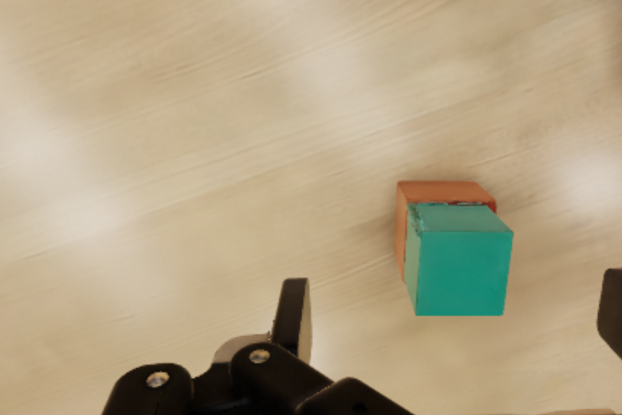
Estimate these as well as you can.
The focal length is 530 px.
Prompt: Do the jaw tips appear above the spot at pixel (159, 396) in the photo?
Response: yes

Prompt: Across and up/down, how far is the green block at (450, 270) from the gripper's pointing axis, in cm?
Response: right by 1.9 cm, then down by 3.3 cm

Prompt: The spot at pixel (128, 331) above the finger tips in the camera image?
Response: no

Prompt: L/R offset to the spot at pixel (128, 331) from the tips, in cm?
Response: left by 17.7 cm

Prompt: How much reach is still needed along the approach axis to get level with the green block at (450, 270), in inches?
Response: ~3.1 in

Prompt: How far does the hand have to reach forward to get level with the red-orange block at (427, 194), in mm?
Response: ~138 mm

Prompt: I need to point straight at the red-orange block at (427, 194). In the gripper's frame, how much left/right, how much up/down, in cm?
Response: right by 1.7 cm, then down by 1.2 cm

